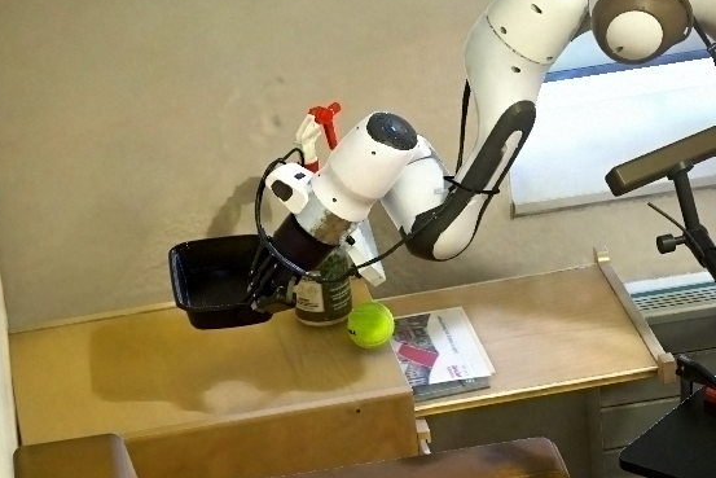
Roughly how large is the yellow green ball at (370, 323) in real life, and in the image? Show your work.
True size ≈ 6.6 cm
Edge pixels: (370, 302), (370, 348)
Apparent size = 348 − 302 = 46 px
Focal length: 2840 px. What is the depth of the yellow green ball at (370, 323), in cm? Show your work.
Distance from the camera = focal length × true size / apparent size = 2840 × 6.6 / 46 = 407.5 cm
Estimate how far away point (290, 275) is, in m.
3.720
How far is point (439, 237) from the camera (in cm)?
364.4
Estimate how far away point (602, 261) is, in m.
4.292
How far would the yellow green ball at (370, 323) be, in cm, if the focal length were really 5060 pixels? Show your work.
Distance from the camera = focal length × true size / apparent size = 5060 × 6.6 / 46 = 726.0 cm
